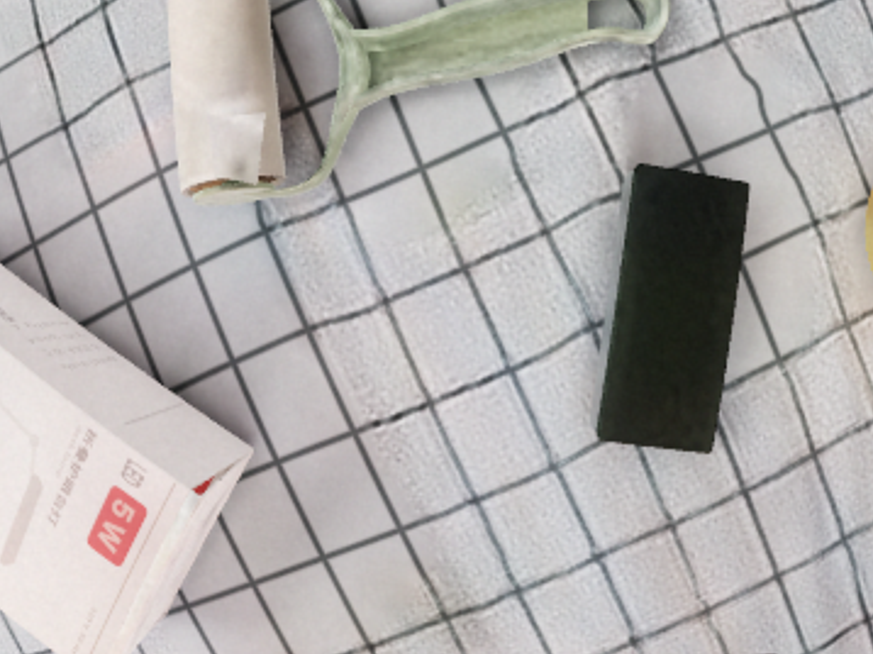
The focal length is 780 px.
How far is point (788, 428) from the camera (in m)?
0.331
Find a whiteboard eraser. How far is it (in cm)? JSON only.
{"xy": [662, 386], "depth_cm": 29.8}
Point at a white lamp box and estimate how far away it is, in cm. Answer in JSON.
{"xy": [3, 425], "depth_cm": 25.4}
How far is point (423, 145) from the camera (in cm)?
32.8
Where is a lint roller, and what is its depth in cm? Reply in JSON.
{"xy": [225, 71], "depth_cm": 28.3}
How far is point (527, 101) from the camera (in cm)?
32.7
